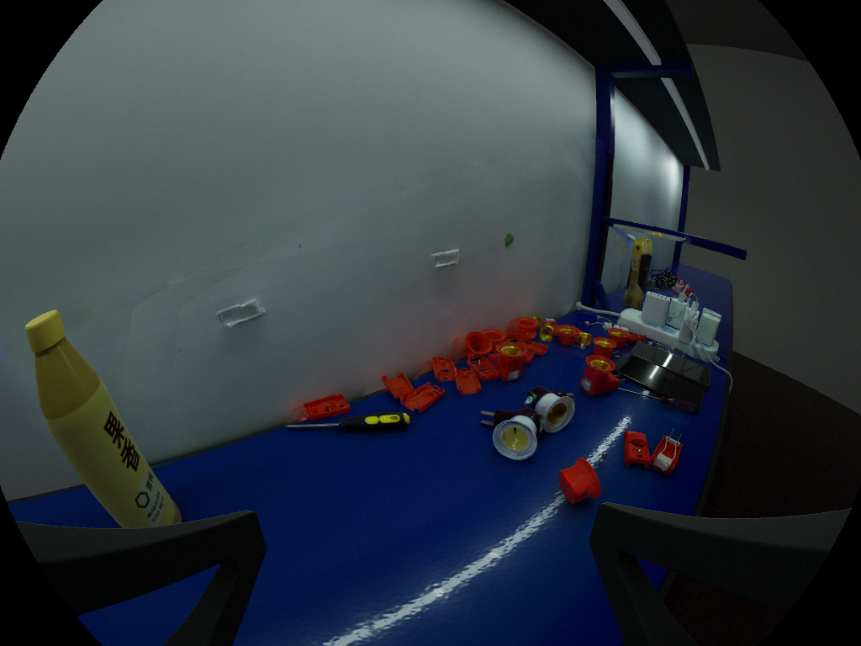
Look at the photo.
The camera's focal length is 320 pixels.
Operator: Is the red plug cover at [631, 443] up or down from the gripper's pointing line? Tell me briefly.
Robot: It's down.
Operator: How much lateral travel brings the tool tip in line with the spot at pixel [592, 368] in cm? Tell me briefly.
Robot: About 21.7 cm to the right.
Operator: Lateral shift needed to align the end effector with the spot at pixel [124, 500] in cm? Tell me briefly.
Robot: Close to 22.5 cm to the left.
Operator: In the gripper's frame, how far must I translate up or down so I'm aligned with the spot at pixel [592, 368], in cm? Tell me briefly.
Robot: Move 1.8 cm down.
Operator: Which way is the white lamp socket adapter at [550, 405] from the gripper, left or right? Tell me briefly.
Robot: That's right.
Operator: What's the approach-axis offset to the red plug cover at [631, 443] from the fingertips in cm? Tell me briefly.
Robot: The red plug cover at [631, 443]: 22.0 cm.
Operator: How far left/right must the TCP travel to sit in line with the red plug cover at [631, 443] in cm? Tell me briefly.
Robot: Close to 22.7 cm to the right.
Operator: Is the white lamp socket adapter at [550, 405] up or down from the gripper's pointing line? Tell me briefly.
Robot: Move down.
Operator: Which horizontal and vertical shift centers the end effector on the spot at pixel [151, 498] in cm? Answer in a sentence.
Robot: 22.0 cm to the left and 8.7 cm down should do it.
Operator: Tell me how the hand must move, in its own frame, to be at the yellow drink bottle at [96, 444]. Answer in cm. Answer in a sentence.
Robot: Move 22.0 cm to the left, 2.7 cm down and 4.8 cm forward.
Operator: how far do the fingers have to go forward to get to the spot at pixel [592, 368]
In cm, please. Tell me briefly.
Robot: I'd say 31.7 cm.
